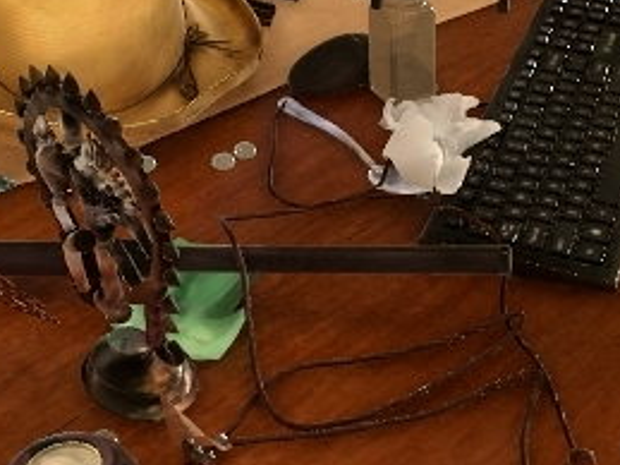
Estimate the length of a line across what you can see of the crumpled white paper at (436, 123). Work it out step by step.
Real size ~ 7.1 cm
Opposite edges: (402, 174), (457, 93)
Size in the image = sqrt((457 - 402)**2 + (174 - 93)**2) = 98 px
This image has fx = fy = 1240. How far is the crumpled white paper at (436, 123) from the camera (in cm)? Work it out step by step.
Distance = focal length * real size / size in the image = 1240 * 7.1 / 98 = 89.8 cm
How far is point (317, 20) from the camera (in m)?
1.20
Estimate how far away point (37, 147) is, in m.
0.72
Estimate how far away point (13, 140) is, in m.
0.97
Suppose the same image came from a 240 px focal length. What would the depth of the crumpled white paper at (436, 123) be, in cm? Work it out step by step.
Distance = focal length * real size / size in the image = 240 * 7.1 / 98 = 17.4 cm
